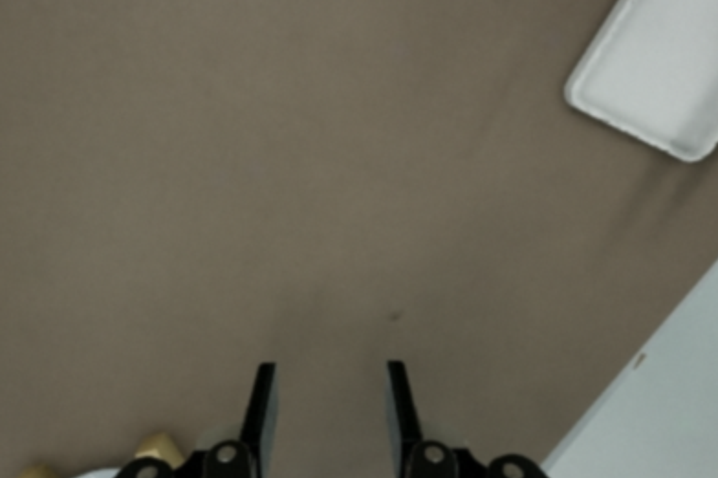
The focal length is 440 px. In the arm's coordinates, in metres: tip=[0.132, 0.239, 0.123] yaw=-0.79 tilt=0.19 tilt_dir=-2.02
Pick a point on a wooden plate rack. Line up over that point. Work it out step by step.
Wooden plate rack: pixel (44, 477)
Spot straight below the gripper: (319, 215)
Offset right in the image ≈ -0.225 m
Offset up in the image ≈ -0.224 m
Image right, in the arm's axes = (cos(yaw), sin(yaw)) = (cos(-0.79), sin(-0.79)) = (0.704, -0.710)
Image up, in the arm's axes = (-sin(yaw), cos(yaw)) = (0.710, 0.704)
Move = offset right × image right + offset up × image up = -0.225 × (0.704, -0.710) + (-0.224) × (0.710, 0.704) = (-0.317, 0.002) m
Goal = tip + move = (0.132, 0.239) + (-0.317, 0.002) = (-0.185, 0.241) m
Length of the move = √((-0.317)² + 0.002²) = 0.317 m
Already lined up (within 0.02 m)? 0.317 ≥ 0.02, so no
